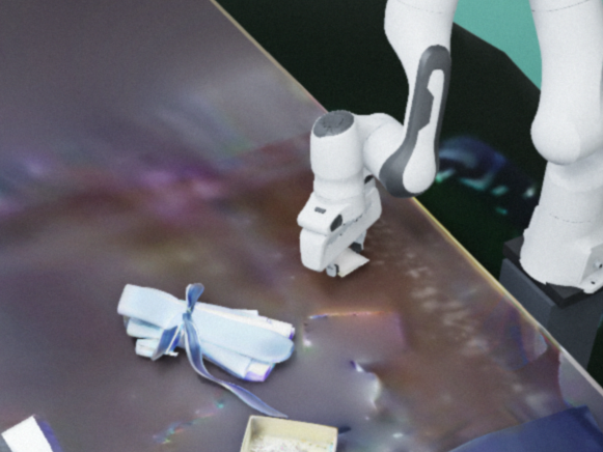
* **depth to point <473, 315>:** 201 cm
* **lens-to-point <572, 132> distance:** 178 cm
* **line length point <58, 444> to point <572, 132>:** 93 cm
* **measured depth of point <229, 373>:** 189 cm
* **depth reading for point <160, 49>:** 265 cm
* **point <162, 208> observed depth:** 221 cm
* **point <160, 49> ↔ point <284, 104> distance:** 36 cm
